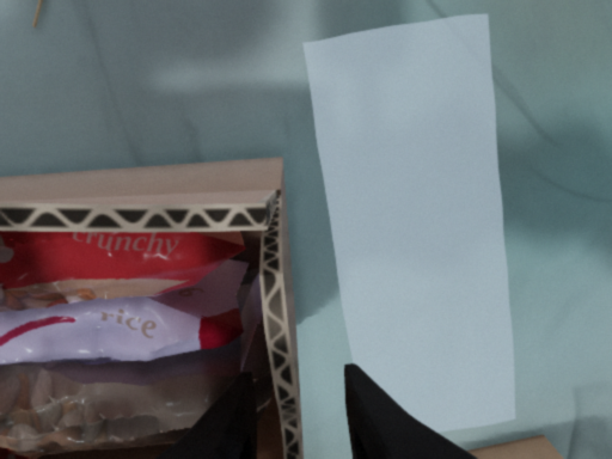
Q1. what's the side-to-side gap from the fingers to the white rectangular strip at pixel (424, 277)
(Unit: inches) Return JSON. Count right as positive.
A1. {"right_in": 3.2}

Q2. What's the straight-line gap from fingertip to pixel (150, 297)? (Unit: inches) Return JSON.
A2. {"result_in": 3.4}

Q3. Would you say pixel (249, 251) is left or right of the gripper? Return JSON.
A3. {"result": "left"}

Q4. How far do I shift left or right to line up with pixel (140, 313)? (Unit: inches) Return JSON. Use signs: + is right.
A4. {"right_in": -2.3}

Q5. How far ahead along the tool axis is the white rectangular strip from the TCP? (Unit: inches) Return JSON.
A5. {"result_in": 5.7}

